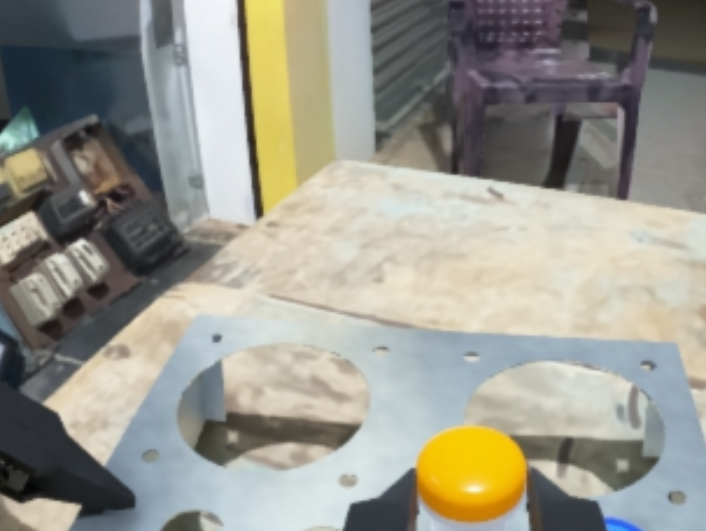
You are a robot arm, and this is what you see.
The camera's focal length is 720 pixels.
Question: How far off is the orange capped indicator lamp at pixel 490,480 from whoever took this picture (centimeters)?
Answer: 16 centimeters

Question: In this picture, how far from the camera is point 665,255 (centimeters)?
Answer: 46 centimeters

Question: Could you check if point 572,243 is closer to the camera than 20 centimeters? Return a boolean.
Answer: false

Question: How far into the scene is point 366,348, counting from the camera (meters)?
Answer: 0.28 meters

